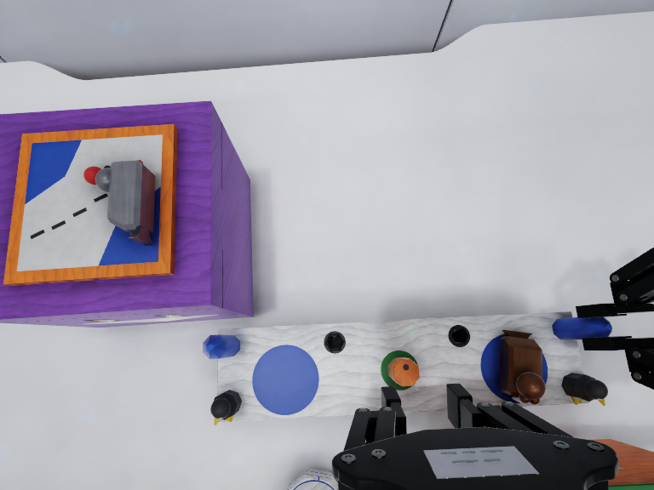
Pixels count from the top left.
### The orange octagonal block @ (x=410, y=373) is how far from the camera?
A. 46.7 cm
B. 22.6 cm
B

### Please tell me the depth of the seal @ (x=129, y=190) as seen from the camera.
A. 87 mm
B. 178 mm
B

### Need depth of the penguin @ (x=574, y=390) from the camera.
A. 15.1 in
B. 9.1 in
B

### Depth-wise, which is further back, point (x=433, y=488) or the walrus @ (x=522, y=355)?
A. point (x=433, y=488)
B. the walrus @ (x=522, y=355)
B

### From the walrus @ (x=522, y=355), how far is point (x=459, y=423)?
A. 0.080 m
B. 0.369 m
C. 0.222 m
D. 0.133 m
A

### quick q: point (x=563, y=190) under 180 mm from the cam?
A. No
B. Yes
A

